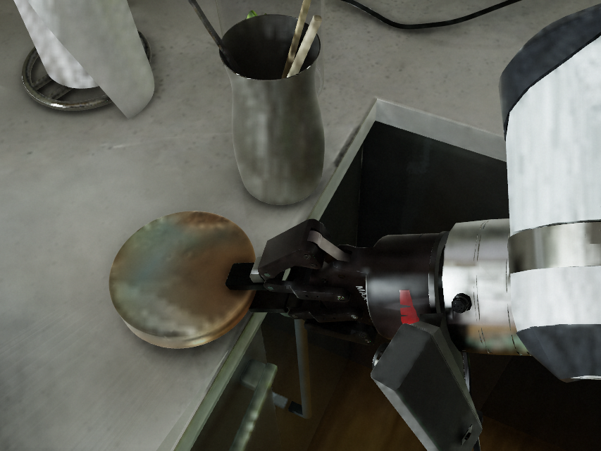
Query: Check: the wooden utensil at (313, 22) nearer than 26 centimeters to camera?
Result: No.
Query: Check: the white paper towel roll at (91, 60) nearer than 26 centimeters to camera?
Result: No.
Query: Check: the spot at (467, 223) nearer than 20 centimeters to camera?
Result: No.
